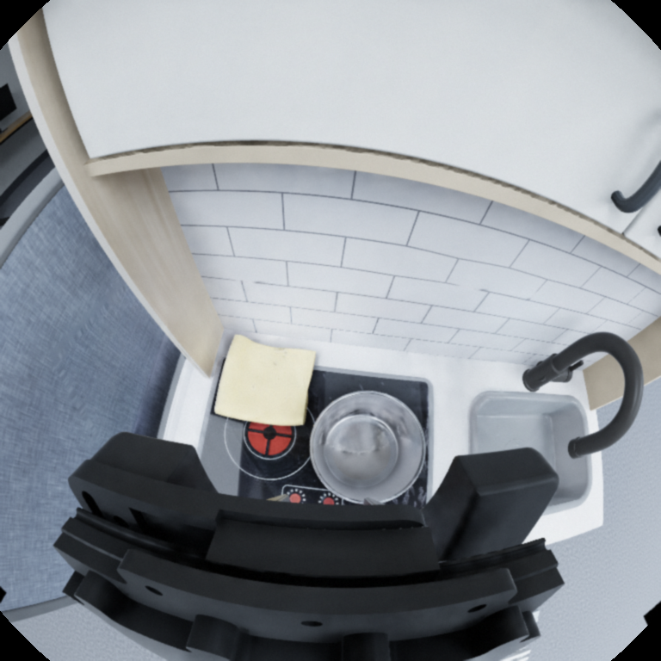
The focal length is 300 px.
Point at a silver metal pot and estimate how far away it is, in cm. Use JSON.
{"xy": [365, 443], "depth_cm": 32.5}
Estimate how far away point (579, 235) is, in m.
0.18
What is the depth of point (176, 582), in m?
0.02
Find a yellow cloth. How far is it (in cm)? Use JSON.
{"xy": [270, 381], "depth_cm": 34.6}
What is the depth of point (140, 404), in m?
0.37
